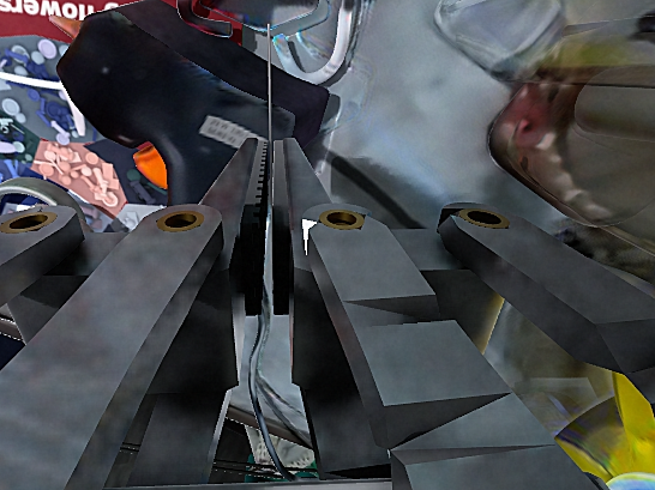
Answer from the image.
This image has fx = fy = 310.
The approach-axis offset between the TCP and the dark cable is 5.3 cm.
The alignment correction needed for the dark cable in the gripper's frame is 1.8 cm left and 20.3 cm down.
